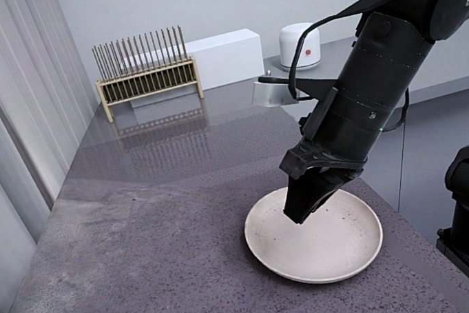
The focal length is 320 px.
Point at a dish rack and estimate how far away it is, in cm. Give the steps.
Location: (109, 92)
Edges: (95, 85), (195, 59)
Span in pixels = sqrt((195 - 95)^2 + (85 - 59)^2) = 103 px
Real span: about 34.2 cm
Distance = focal length * real span / span in pixels = 320 * 34.2 / 103 = 106.3 cm
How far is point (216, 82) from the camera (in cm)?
122.0
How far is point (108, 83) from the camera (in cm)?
107.3
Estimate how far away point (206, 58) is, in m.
1.176
